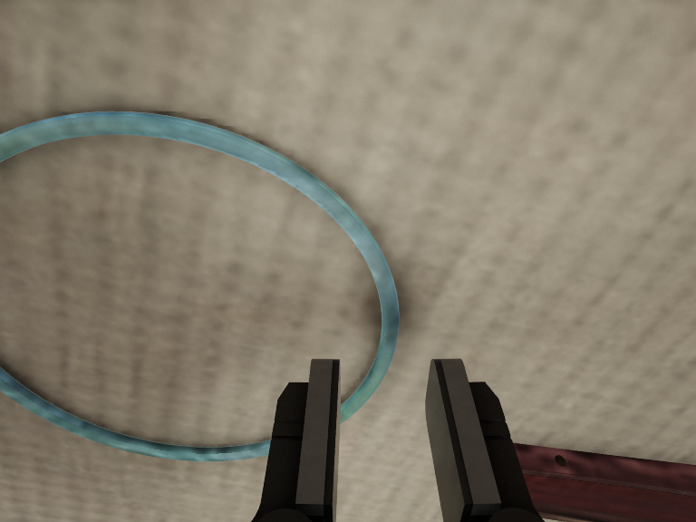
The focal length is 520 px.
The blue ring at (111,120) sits 110 millimeters from the camera.
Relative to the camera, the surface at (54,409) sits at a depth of 172 millimeters.
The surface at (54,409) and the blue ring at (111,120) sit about 111 millimeters from each other.
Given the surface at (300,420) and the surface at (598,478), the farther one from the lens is the surface at (598,478).
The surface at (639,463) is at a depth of 192 millimeters.
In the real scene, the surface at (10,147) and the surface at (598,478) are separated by 203 millimeters, point to point.
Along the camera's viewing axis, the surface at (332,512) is 94 millimeters out.
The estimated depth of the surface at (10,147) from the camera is 113 millimeters.
